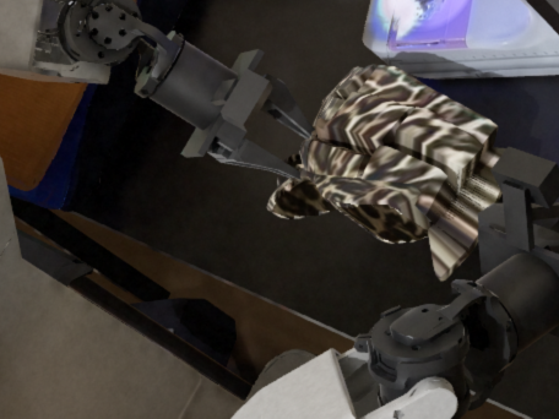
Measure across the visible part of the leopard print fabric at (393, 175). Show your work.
Real span ≈ 13.4 cm
Opposite edges: (366, 230), (437, 92)
Span in the image = √((437 − 366)² + (230 − 92)²) = 155 px
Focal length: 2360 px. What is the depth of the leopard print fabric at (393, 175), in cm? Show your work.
Depth = focal length × real span / span in the image = 2360 × 13.4 / 155 = 204.0 cm
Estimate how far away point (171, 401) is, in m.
2.119
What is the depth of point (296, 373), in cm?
158.7
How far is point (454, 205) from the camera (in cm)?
196.4
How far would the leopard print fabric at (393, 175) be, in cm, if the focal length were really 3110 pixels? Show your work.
Depth = focal length × real span / span in the image = 3110 × 13.4 / 155 = 268.9 cm
